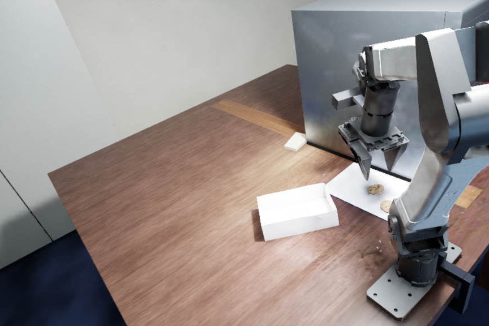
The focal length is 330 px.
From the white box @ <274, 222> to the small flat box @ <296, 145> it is 329 millimeters.
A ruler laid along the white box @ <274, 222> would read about 179 millimeters.
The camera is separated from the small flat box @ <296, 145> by 1041 millimeters.
